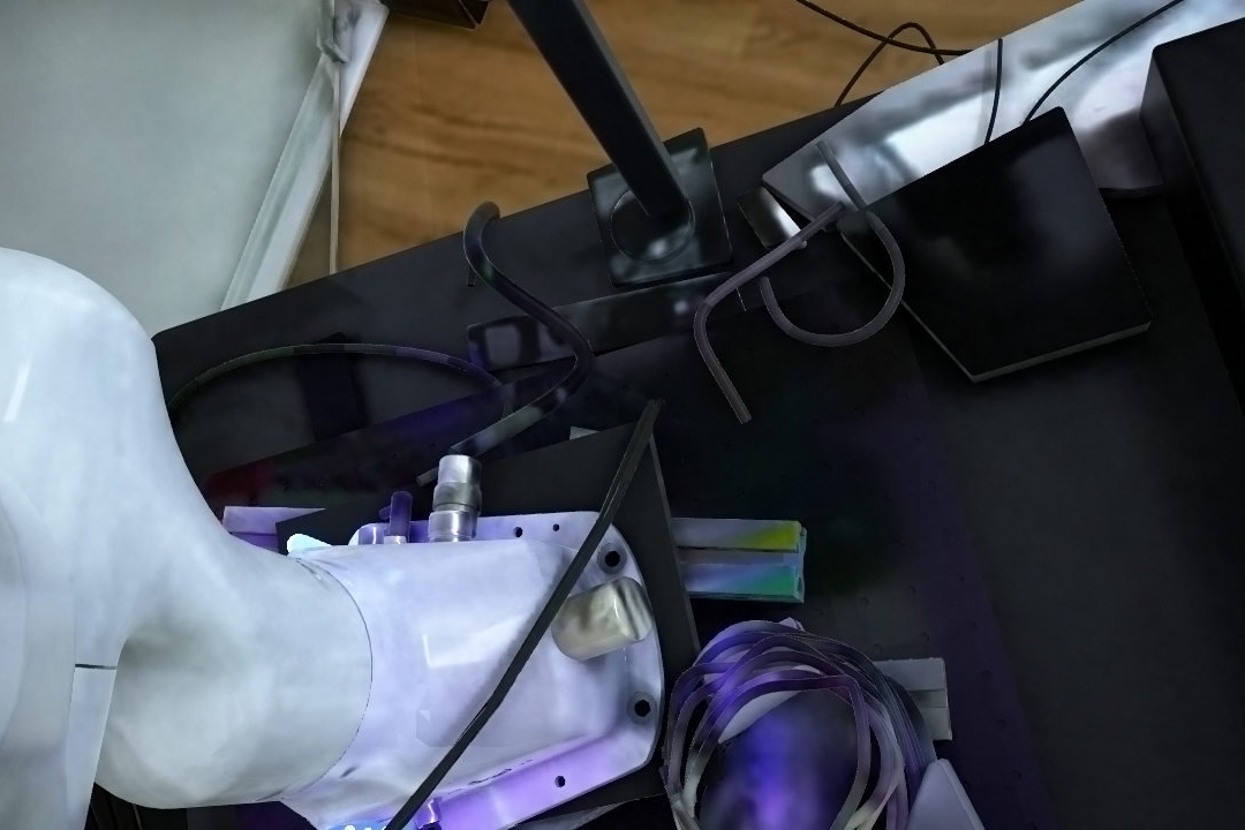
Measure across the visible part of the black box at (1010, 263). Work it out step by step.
Actual size ≈ 11.4 cm
Edge pixels: (911, 313), (1108, 215)
Size in the image = √((1108 − 911)² + (313 − 215)²) = 220 px
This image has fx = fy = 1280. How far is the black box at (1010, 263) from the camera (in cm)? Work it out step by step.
Depth = focal length × actual size ÷ size in the image = 1280 × 11.4 ÷ 220 = 66.3 cm
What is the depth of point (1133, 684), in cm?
66.3
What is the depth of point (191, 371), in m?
0.880
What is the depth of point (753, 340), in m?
0.744
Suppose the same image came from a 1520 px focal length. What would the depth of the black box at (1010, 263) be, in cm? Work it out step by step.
Depth = focal length × actual size ÷ size in the image = 1520 × 11.4 ÷ 220 = 78.8 cm
